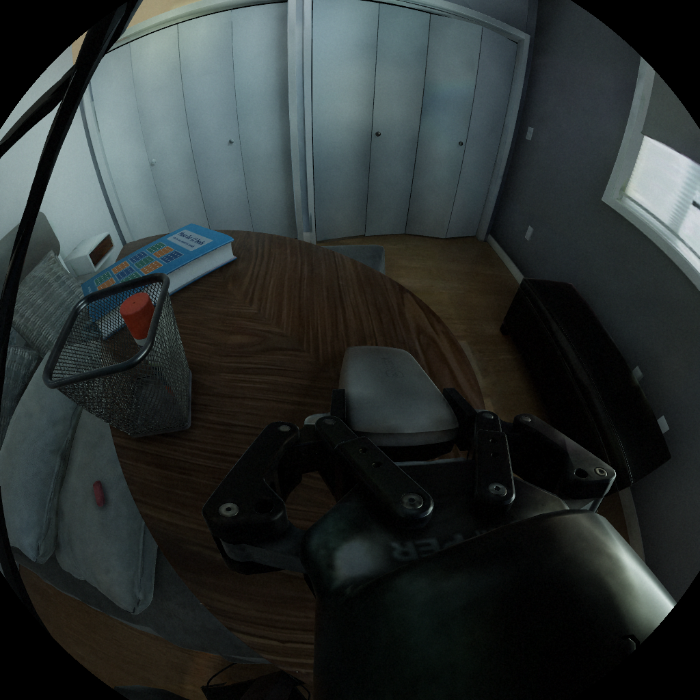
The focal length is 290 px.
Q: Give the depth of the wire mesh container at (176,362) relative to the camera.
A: 19.9 centimeters.
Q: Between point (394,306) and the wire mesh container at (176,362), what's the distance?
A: 25.2 centimeters.
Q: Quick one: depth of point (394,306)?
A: 34.7 centimeters.
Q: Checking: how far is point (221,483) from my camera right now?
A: 7.4 centimeters.
